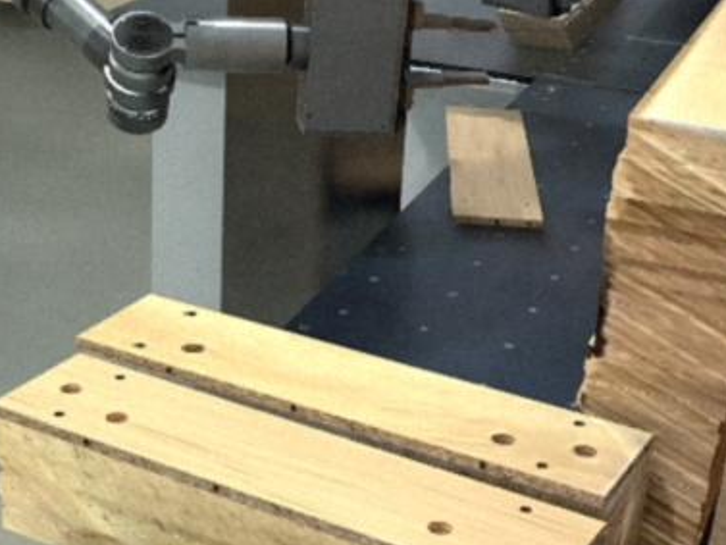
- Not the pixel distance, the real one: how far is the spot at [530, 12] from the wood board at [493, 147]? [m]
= 0.25
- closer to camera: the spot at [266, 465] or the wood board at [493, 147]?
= spot at [266, 465]
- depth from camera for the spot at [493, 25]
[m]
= 1.42
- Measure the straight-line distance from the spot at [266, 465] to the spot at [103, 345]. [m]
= 0.18
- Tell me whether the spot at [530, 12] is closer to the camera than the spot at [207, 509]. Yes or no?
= no
